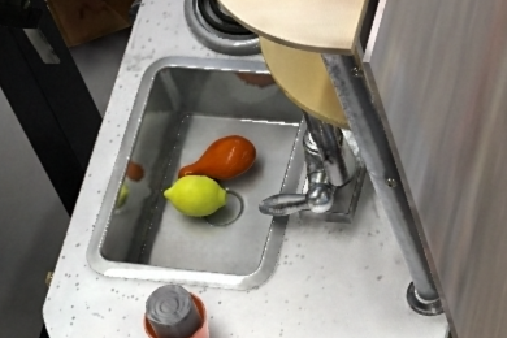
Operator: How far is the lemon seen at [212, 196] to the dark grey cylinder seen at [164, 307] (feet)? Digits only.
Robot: 0.7
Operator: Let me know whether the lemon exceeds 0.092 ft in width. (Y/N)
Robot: Y
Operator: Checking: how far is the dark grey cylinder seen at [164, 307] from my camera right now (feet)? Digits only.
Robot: 7.8
